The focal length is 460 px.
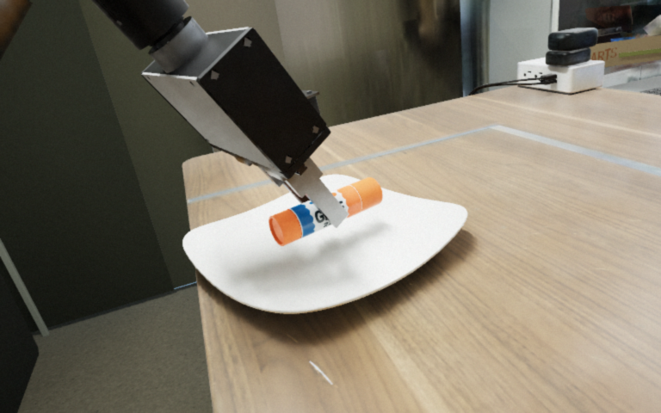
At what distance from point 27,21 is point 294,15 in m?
0.93

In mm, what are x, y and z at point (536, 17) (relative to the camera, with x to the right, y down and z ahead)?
(817, -749, 1842)

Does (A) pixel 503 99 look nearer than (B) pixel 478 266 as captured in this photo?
No

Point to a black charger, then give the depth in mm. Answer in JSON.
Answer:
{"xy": [589, 38], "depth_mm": 788}

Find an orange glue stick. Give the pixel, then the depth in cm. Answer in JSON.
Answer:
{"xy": [293, 224], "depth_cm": 37.8}

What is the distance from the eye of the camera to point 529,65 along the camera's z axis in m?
0.88

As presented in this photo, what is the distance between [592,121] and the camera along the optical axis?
2.152ft

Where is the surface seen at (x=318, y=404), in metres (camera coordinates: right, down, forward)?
(-0.007, 0.112, 0.262)

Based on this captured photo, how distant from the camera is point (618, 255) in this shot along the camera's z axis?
0.35 metres

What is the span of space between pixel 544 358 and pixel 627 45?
2031 mm

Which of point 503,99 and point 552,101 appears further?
point 503,99

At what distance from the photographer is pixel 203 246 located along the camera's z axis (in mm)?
421

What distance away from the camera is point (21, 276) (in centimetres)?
183.9

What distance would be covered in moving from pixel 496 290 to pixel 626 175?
25.3 centimetres

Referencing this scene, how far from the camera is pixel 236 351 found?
31.4cm

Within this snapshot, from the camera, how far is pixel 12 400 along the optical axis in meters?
1.52

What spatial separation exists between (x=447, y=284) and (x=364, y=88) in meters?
1.76

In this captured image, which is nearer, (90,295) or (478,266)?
(478,266)

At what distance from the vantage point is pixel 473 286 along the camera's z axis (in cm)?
34.2
